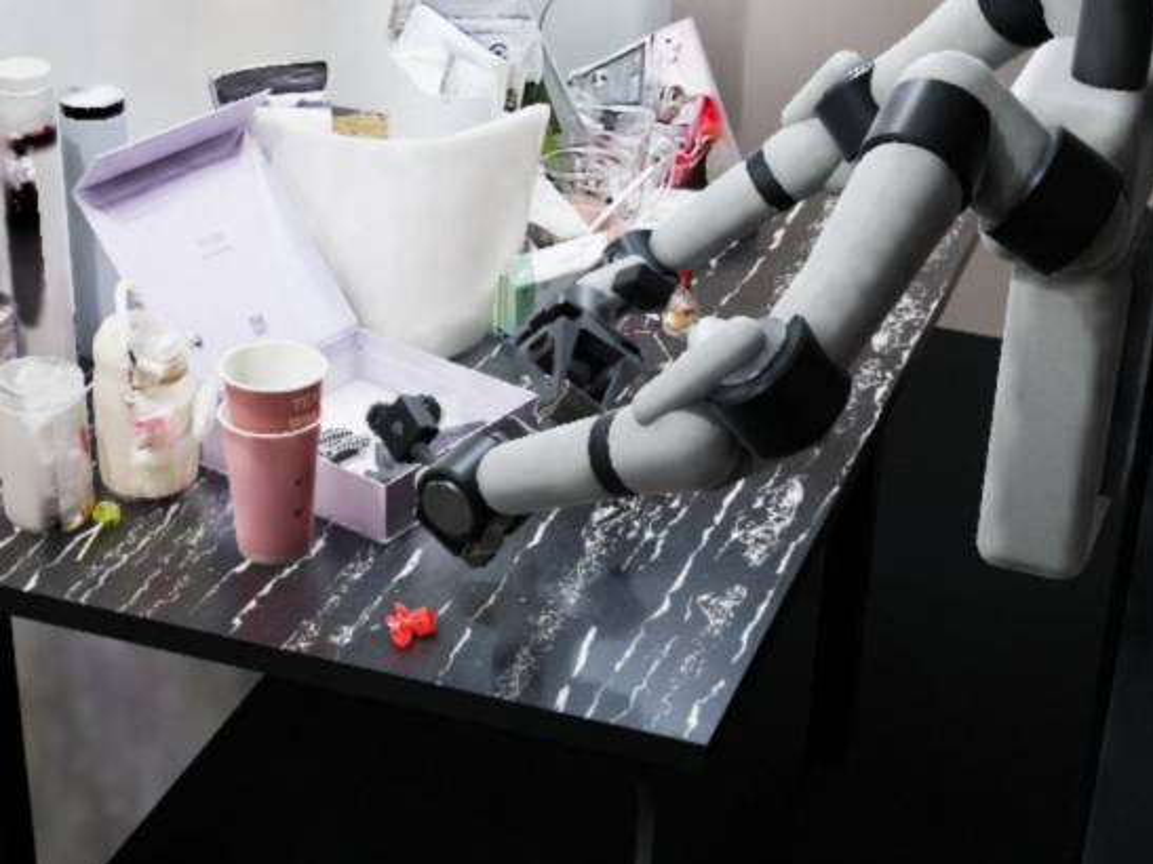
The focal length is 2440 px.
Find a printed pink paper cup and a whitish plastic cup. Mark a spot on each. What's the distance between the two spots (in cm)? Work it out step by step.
Printed pink paper cup: pixel (275, 390), depth ≈ 202.1 cm
Whitish plastic cup: pixel (51, 456), depth ≈ 210.9 cm
Offset across the image ≈ 21.4 cm
Depth offset = 210.9 − 202.1 = 8.8 cm
Straight-line distance = √(offset across the image² + depth offset²) = √(21.4² + 8.8²) = 23.1 cm
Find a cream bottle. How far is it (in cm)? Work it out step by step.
Position in the image: (159, 449)
Edge pixels: (97, 440), (210, 430)
Apparent size = √((210 − 97)² + (440 − 430)²) = 113 px
Physical size ≈ 10.4 cm
Distance = focal length × physical size / apparent size = 2440 × 10.4 / 113 = 224.6 cm
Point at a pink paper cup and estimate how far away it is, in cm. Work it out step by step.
Position in the image: (277, 502)
Edge pixels: (229, 480), (316, 484)
Apparent size = √((316 − 229)² + (484 − 480)²) = 87 px
Physical size ≈ 7.3 cm
Distance = focal length × physical size / apparent size = 2440 × 7.3 / 87 = 204.7 cm
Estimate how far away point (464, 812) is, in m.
3.032
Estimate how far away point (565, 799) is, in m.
3.065
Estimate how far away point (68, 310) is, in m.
2.323
